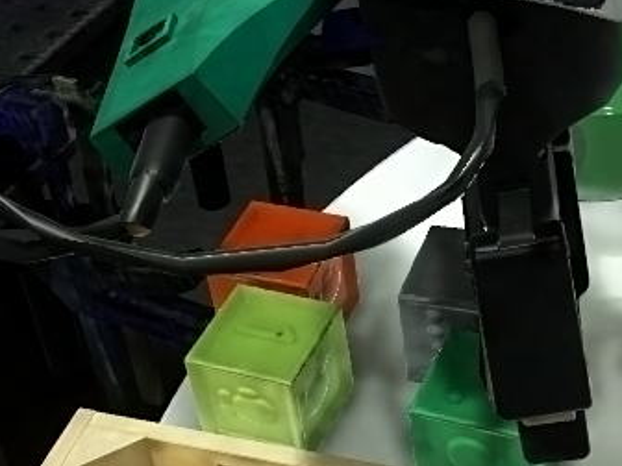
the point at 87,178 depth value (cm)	82.0
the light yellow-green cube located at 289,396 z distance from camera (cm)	63.5
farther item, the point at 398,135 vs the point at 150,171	point at 398,135
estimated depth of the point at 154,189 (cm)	34.8
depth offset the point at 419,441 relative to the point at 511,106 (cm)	21.4
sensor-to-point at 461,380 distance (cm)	62.2
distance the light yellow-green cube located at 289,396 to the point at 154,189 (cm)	30.0
